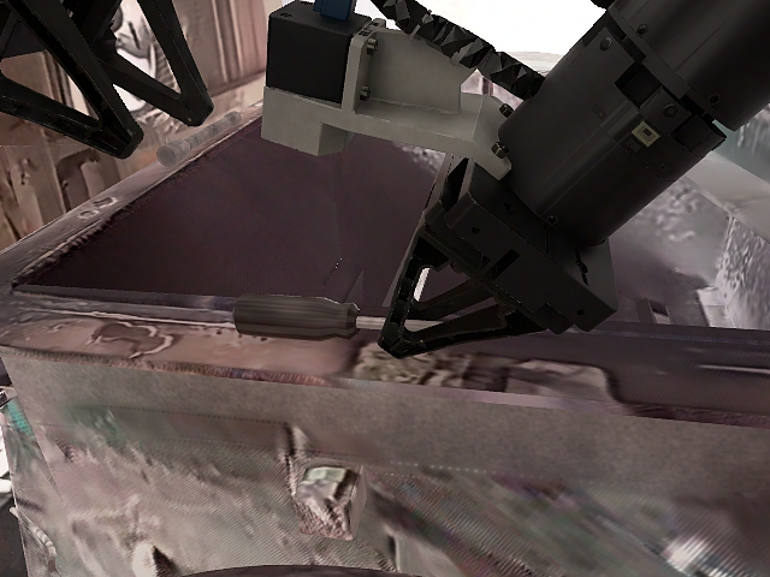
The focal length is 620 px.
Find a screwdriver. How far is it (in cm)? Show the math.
Position in the image: (319, 323)
Opposite edges: (307, 340), (309, 297)
Size in pixels = sqrt((309 - 307)**2 + (340 - 297)**2) = 43 px
Actual size ~ 2.0 cm
Distance from the camera = focal length * actual size / size in pixels = 620 * 2.0 / 43 = 28.8 cm
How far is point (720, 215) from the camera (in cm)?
84.2
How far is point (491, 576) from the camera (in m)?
0.36
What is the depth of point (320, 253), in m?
0.90
